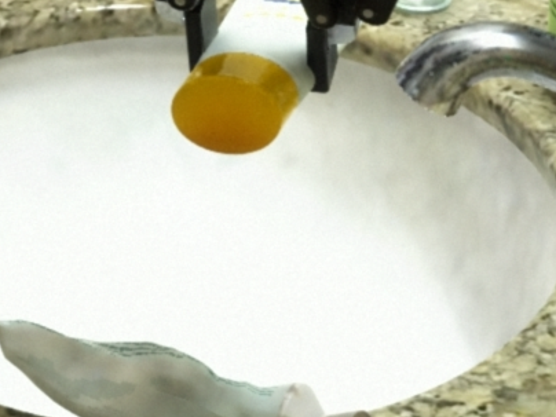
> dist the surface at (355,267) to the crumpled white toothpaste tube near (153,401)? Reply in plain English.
0.41 metres or so.
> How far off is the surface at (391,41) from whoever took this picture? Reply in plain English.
About 1.45 metres.
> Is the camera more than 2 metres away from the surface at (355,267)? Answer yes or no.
No.
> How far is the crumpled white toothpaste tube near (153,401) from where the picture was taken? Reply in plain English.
Around 1.08 metres.
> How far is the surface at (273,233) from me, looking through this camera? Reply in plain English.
That's 1.49 metres.
